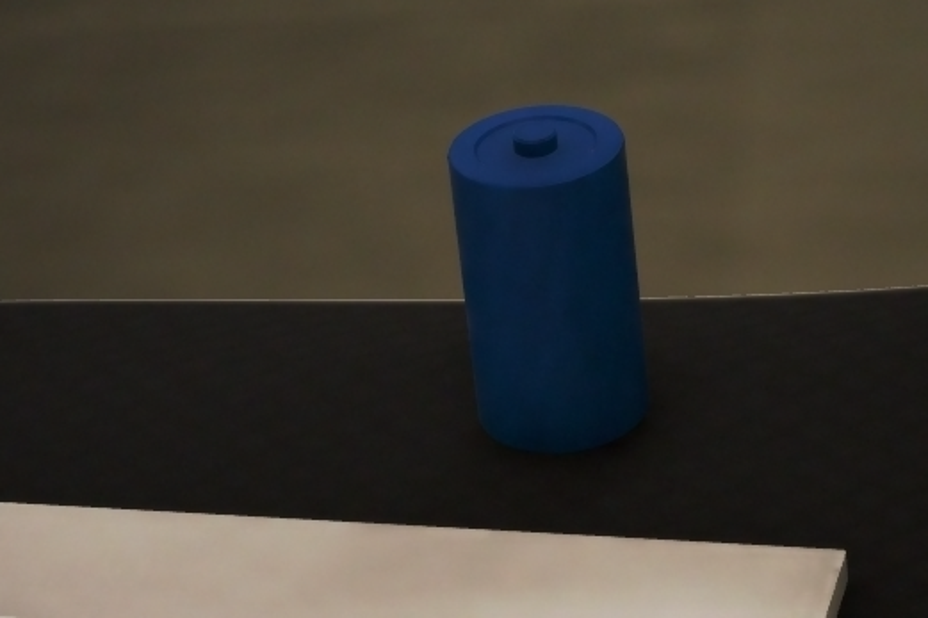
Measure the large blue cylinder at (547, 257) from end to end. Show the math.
Actual size ≈ 6.6 cm
Endpoints: (531, 107), (569, 452)
Apparent size = √((569 - 531)² + (452 - 107)²) = 347 px
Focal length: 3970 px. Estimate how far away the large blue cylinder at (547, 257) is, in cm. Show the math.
Depth = focal length × actual size / apparent size = 3970 × 6.6 / 347 = 75.5 cm
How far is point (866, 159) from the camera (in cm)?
243.0
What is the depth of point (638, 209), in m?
2.400
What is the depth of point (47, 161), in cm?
252.8
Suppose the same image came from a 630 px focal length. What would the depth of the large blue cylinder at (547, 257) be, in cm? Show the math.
Depth = focal length × actual size / apparent size = 630 × 6.6 / 347 = 12.0 cm
